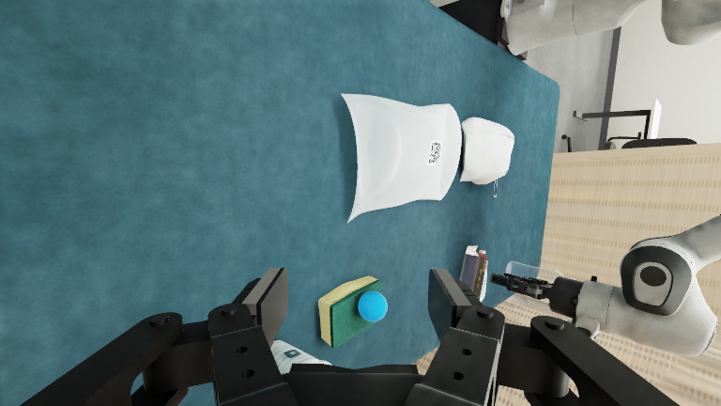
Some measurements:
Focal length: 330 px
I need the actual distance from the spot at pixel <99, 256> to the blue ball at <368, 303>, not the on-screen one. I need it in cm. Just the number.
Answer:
32.8
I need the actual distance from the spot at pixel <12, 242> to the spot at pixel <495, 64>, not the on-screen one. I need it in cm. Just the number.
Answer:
89.0
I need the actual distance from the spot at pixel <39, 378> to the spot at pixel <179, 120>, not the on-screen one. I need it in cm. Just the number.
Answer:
25.4
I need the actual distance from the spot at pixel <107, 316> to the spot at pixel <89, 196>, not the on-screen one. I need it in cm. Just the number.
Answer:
11.3
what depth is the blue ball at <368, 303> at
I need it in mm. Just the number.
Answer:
489
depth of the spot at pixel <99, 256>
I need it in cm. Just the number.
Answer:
29.9
